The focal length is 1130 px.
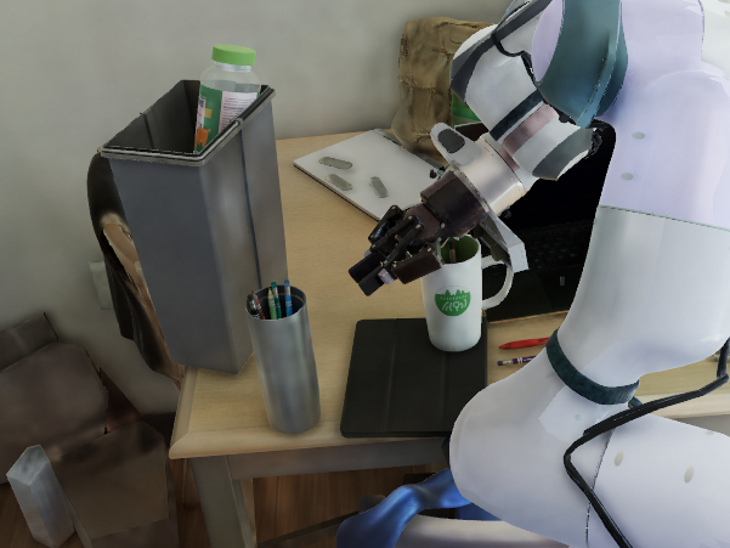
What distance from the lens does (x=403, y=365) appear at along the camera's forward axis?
1581 millimetres

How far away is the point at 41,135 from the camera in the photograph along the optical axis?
2234 millimetres

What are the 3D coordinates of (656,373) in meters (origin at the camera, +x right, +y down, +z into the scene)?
(0.394, 0.135, 1.533)

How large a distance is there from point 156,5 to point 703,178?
1.526 metres

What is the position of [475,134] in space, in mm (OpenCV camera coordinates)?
(165, -209, 1702)

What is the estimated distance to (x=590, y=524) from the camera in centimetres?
78.8

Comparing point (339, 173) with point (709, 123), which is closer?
point (709, 123)

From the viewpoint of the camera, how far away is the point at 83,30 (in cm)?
211.8

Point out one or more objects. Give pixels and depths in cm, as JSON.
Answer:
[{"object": "brown box", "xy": [129, 537], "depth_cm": 228.8}, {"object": "metal tumbler", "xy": [287, 385], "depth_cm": 144.8}, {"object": "grey trash bin", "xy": [235, 225], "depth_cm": 153.1}]

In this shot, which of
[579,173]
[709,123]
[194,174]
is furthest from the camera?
[579,173]

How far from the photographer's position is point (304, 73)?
2.172 metres

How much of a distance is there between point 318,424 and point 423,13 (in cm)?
92.5

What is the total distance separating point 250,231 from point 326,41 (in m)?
0.673

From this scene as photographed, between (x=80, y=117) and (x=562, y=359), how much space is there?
1.617 m

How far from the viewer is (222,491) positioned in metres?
1.574

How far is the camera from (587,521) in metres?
0.794

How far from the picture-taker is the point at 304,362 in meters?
1.443
